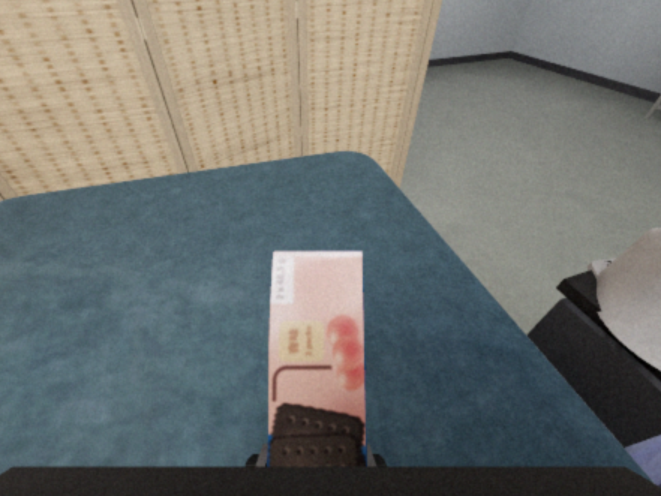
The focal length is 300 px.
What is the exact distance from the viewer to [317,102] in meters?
1.196

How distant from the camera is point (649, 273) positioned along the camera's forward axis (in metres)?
0.320

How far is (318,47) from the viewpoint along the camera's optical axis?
1.062 meters

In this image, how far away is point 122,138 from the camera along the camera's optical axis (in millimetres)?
842

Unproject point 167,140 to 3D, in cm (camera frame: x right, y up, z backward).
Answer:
(-50.2, 33.0, -88.4)

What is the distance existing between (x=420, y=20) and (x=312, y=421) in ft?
4.542

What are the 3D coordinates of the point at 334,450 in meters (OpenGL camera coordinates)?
(0.001, -0.098, -0.150)

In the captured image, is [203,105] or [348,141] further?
[348,141]

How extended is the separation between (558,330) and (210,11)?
41.46 inches

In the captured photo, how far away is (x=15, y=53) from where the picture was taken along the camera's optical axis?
2.111 ft

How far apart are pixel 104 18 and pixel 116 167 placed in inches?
15.24

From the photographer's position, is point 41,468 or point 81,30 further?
point 81,30

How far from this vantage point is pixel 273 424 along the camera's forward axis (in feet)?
0.495

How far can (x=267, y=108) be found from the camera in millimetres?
1091

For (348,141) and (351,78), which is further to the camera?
(348,141)

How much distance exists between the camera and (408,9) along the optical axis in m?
1.083

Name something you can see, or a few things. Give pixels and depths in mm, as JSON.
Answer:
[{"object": "biscuit box", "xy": [309, 297], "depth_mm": 161}]

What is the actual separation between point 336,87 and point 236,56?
0.419m
